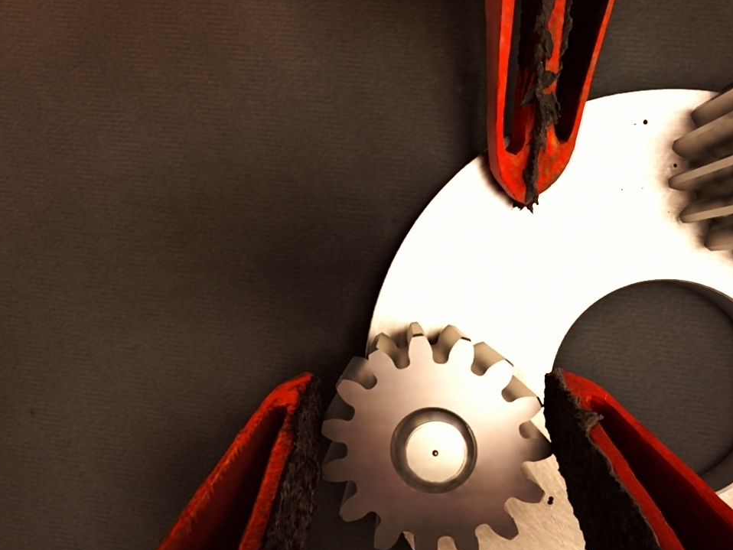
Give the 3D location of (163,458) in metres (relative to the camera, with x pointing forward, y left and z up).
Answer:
(0.124, 0.053, -0.048)

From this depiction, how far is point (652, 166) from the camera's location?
0.352 ft

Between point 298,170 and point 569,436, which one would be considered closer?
point 569,436

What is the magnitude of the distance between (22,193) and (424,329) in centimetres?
11.2

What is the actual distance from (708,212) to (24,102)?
0.17 meters

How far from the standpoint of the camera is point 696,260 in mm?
106

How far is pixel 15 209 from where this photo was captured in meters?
0.13

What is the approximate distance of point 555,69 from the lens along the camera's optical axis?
0.09 meters

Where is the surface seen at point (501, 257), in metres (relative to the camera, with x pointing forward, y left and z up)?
(0.110, -0.031, 0.004)

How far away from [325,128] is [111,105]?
58 mm

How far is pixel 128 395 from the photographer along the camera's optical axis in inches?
4.90

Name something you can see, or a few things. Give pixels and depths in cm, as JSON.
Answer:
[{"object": "silver gear", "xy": [512, 405], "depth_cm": 8.4}]

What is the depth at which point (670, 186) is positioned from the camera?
0.347 feet

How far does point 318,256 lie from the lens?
12.1 centimetres

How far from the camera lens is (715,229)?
10.4cm

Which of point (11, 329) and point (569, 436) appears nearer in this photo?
point (569, 436)

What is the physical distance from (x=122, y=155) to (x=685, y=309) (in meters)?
0.15

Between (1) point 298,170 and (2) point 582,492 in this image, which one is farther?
(1) point 298,170
